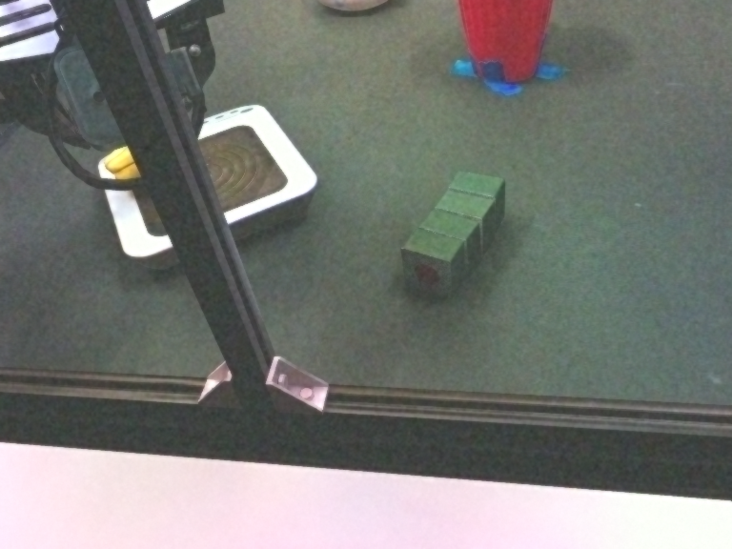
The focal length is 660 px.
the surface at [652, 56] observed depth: 637mm
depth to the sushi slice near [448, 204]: 464mm
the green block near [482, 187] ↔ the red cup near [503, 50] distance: 202mm
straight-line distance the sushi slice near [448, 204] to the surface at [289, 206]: 123mm
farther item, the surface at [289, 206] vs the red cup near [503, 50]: the red cup near [503, 50]
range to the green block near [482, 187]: 472mm
